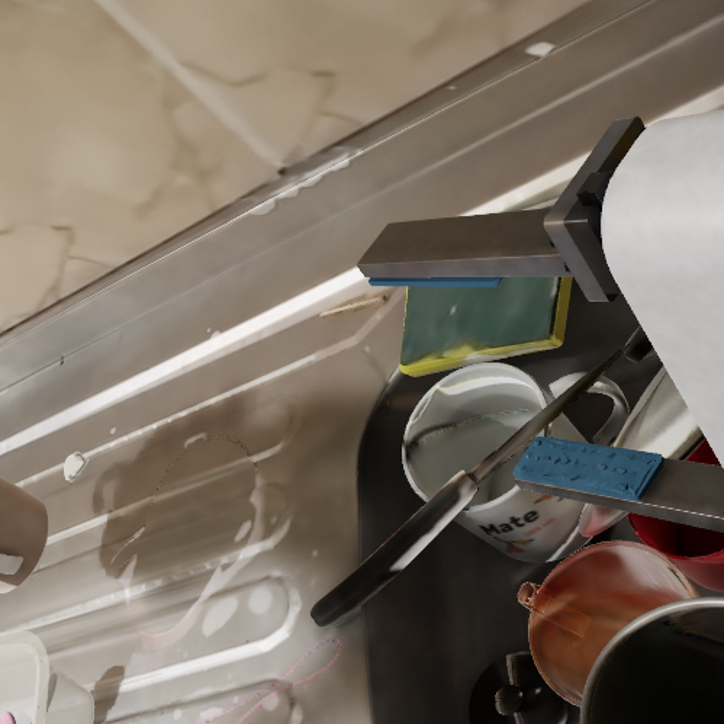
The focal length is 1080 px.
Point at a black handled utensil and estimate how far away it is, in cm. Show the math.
Location: (327, 610)
Endpoints: (317, 625), (612, 354)
Size in the image = √((612 - 317)² + (625 - 354)²) = 401 px
Actual size ≈ 22.1 cm
Distance = focal length × actual size / size in the image = 1080 × 22.1 / 401 = 59.5 cm
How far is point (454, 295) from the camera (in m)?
0.645
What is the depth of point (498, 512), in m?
0.592
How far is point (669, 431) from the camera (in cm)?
50.0
